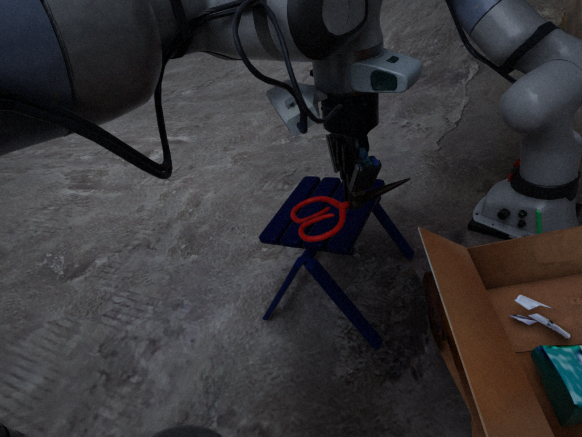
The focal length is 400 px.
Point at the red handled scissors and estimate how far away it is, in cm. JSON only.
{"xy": [314, 217], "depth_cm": 61.3}
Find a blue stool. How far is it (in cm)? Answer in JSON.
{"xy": [336, 244], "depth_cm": 74.3}
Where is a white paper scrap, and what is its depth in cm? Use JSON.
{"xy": [567, 337], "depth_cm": 56.5}
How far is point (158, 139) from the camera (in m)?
2.174
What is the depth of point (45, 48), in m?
0.206
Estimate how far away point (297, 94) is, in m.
0.358
